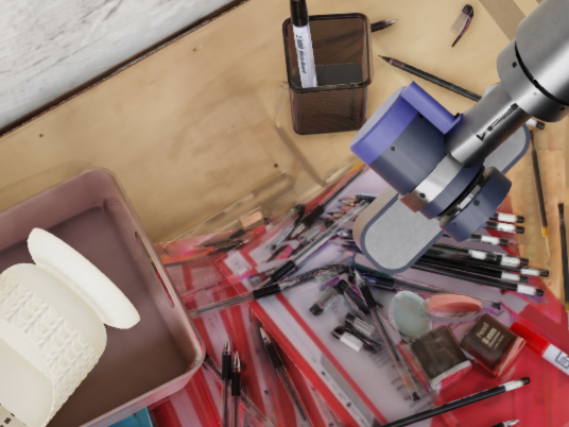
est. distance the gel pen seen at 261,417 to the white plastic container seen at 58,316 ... 0.8 feet
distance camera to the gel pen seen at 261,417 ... 5.4 feet
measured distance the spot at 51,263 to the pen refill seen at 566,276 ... 1.6 feet
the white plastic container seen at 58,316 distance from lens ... 4.9 feet
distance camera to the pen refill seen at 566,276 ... 5.6 feet
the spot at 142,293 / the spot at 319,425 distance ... 0.6 feet
